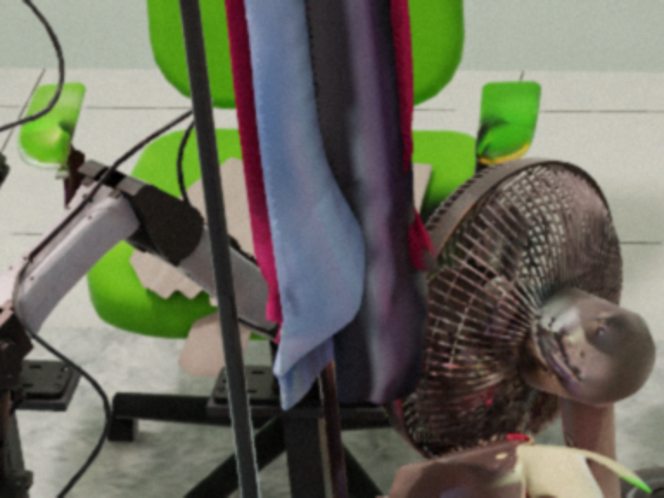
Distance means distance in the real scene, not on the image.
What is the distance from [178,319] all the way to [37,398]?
2.059ft

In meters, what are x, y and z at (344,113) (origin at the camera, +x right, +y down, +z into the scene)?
(0.012, -0.129, 3.076)

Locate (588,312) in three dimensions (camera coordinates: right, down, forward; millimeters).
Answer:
(268, 66, 3382)

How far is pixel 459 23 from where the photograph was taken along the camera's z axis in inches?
184.05

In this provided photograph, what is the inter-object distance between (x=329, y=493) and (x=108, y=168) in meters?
0.576

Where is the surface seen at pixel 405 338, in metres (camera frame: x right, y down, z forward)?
(0.074, 0.090, 3.271)

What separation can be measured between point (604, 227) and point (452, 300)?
0.191 metres

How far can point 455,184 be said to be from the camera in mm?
4593

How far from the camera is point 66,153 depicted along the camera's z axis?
443.2 cm

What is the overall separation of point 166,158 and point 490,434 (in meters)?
1.388

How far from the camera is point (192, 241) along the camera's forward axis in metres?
3.492

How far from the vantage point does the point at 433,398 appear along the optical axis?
11.345 feet

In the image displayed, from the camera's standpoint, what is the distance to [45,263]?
3382 millimetres

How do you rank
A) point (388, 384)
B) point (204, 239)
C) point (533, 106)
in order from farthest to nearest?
point (533, 106) → point (204, 239) → point (388, 384)

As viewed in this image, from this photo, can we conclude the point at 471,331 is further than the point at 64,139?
No

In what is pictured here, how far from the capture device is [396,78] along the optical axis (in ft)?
10.302

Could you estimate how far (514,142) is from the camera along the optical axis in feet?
14.238

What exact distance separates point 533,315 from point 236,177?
1.296m

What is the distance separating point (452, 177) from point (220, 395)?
940mm

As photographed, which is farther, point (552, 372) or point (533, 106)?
point (533, 106)

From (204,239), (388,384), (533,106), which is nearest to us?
(388,384)

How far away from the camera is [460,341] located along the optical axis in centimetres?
341.9
